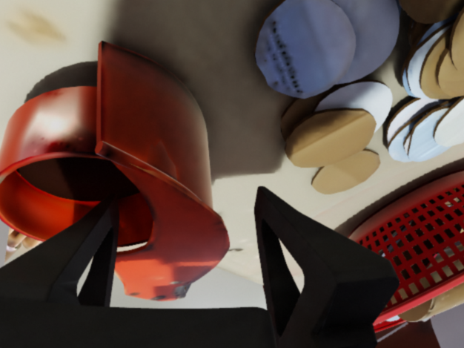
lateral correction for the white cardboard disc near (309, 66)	Right
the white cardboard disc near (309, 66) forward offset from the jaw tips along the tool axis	21mm
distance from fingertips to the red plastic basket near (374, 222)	213mm
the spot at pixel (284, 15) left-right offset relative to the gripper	Right: 35mm
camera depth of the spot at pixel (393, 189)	266mm
